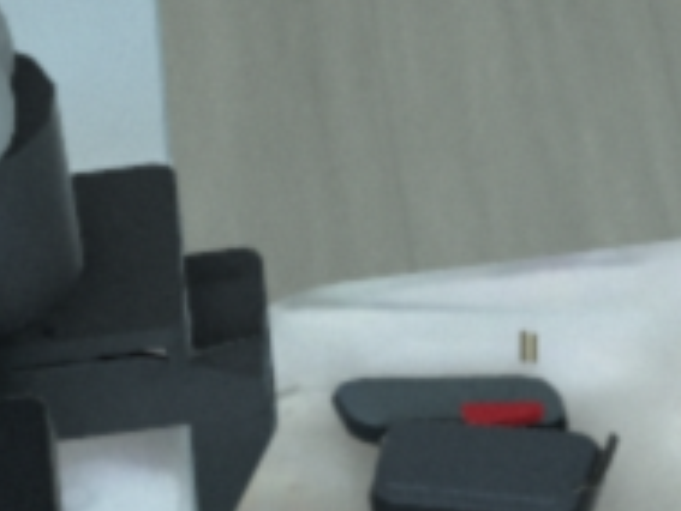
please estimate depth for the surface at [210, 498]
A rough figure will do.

It's roughly 1.00 m from the lens.

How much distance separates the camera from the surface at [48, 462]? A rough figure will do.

About 0.90 m.

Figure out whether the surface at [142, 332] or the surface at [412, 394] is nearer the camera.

That would be the surface at [142, 332].

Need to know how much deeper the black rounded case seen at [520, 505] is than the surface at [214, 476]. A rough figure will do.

Around 0.23 m deeper.

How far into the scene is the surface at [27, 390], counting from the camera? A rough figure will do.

That's 0.96 m.

